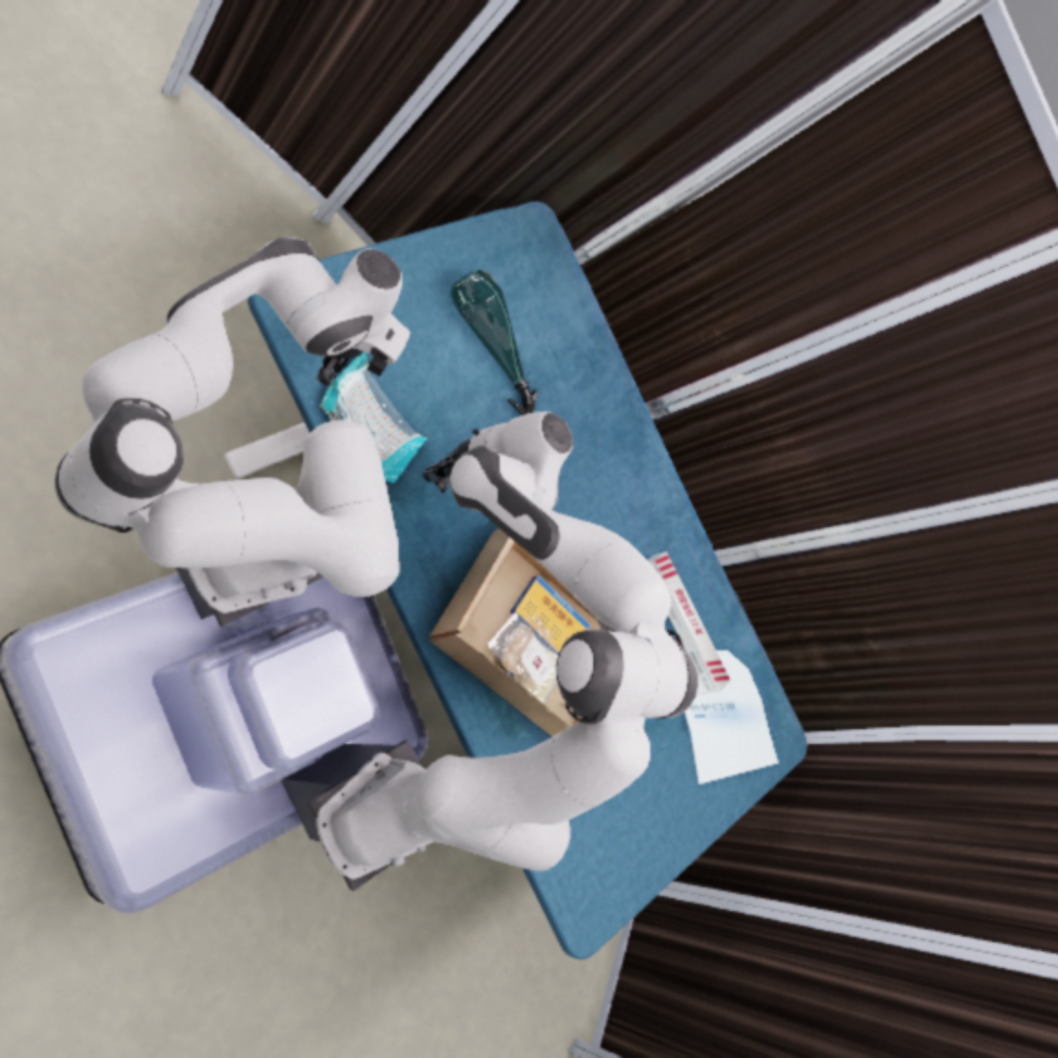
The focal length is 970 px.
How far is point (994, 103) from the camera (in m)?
1.52
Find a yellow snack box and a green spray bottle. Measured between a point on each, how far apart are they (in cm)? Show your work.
Yellow snack box: at (542, 605), depth ≈ 194.5 cm
Green spray bottle: at (483, 305), depth ≈ 191.2 cm
Difference in the image plane ≈ 60.2 cm
Depth difference = 194.5 − 191.2 = 3.3 cm
Total distance = √(difference in the image plane² + depth difference²) = √(60.2² + 3.3²) = 60.3 cm
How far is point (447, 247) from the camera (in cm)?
199.9
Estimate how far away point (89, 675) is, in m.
1.82
